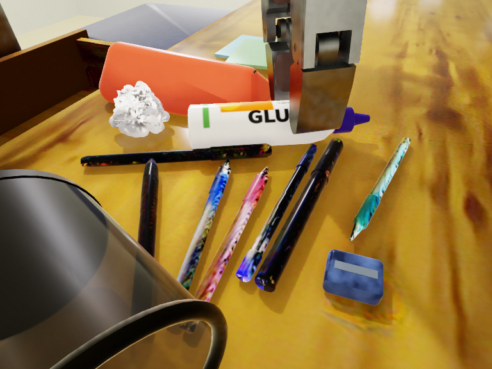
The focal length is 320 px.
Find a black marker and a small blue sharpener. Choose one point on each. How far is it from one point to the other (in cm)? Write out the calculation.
Black marker: at (281, 258), depth ~ 17.3 cm
Small blue sharpener: at (359, 282), depth ~ 16.3 cm
Gap in the image plane ~ 4.0 cm
Depth gap = 17.3 - 16.3 = 1.0 cm
Total distance = sqrt(gap in the image plane**2 + depth gap**2) = sqrt(4.0**2 + 1.0**2) = 4.1 cm
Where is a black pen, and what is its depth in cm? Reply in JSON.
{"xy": [264, 240], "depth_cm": 18.9}
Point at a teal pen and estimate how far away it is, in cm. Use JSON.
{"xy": [364, 221], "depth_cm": 19.9}
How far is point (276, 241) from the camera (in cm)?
18.3
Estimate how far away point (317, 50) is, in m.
0.190
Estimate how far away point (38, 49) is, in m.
0.530
